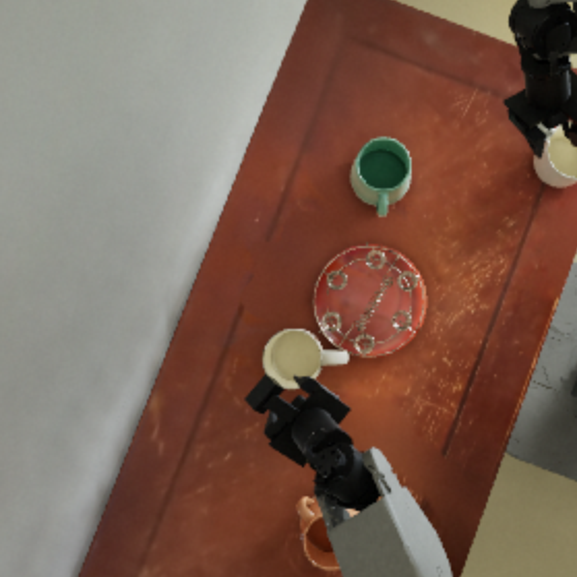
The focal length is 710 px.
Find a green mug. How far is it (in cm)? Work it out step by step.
Location: (385, 178)
Edges: (358, 196), (406, 149)
Span in the image = sqrt((406 - 358)**2 + (196 - 149)**2) = 67 px
Real span ~ 10.7 cm
Depth = focal length * real span / span in the image = 710 * 10.7 / 67 = 113.4 cm
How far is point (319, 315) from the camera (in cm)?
115.6
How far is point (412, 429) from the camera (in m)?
1.16
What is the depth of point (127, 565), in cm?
114.1
